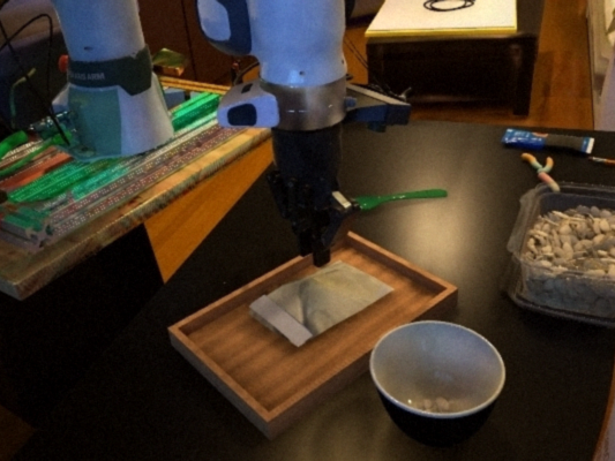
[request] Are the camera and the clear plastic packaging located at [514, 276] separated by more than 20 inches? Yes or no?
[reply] Yes.
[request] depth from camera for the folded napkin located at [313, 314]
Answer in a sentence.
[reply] I'd say 27.0 inches.
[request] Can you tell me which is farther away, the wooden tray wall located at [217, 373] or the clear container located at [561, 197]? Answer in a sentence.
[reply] The clear container, it's more distant.
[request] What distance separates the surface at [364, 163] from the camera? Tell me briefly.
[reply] Around 40.8 inches.
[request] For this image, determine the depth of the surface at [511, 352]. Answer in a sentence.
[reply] The surface at [511, 352] sits about 25.6 inches away.
